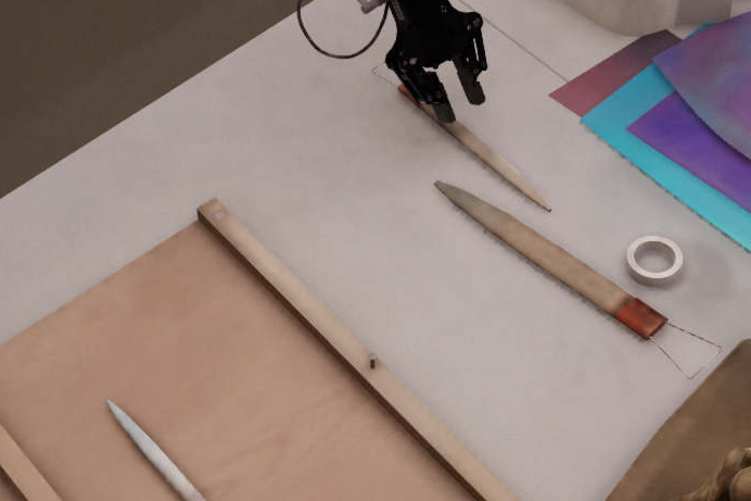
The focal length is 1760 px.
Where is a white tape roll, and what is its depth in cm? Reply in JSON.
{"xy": [640, 276], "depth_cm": 145.6}
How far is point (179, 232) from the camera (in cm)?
154.5
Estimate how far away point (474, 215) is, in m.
1.519
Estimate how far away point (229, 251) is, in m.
1.526
